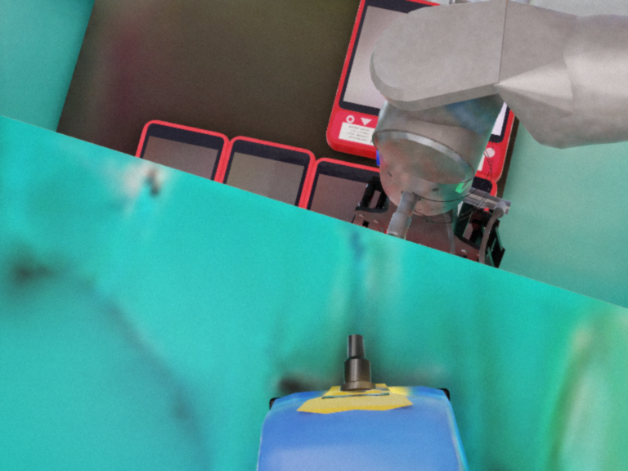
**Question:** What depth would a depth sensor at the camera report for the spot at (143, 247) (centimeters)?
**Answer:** Approximately 100.4 cm.

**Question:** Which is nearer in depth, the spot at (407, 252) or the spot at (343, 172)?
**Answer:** The spot at (407, 252), I think.

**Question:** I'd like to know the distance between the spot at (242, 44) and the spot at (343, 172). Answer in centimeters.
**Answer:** Somewhere around 13.2 cm.

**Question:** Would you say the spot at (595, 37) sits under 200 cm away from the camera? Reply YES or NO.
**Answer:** YES

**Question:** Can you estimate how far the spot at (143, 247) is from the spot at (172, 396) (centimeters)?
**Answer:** approx 7.3 cm

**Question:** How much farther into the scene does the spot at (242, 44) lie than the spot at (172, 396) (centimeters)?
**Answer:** I'd say 58.8 cm.

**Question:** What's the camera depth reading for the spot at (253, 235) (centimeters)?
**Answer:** 100.3 cm or so.

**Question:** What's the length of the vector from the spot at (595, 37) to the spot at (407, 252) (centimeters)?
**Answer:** Around 20.5 cm.

